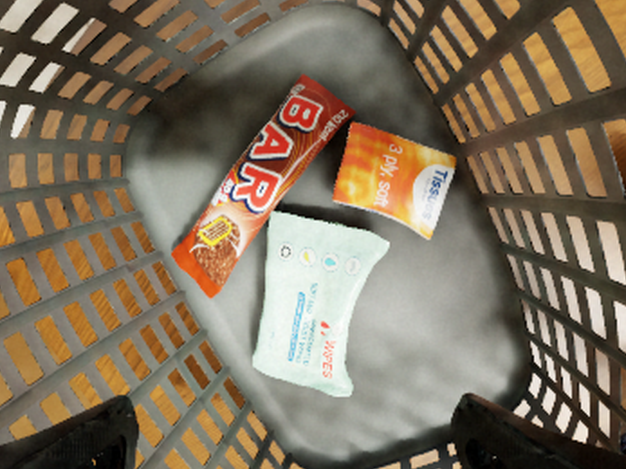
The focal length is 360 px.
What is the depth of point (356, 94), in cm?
23.0
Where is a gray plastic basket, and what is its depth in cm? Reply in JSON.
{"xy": [412, 386], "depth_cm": 28.5}
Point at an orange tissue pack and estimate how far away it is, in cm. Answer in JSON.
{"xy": [365, 177], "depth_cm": 21.7}
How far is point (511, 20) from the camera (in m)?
0.092
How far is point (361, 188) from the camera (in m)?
0.220
